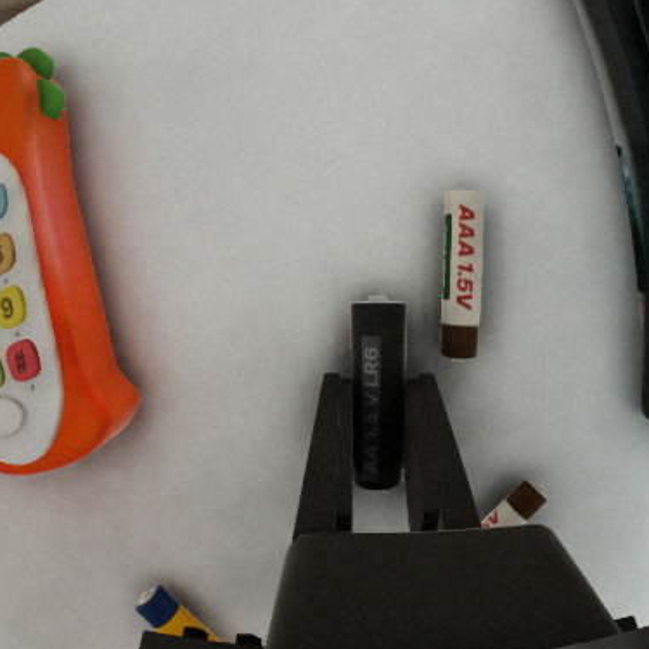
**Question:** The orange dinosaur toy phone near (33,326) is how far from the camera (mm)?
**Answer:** 101 mm

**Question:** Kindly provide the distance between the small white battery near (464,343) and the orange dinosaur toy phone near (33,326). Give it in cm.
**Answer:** 11.2 cm

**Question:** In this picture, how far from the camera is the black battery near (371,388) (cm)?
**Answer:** 10.7 cm

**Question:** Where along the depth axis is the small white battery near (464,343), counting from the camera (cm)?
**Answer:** 10.9 cm

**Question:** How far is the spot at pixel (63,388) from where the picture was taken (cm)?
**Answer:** 10.4 cm

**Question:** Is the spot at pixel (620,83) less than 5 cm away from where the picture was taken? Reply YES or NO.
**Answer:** NO

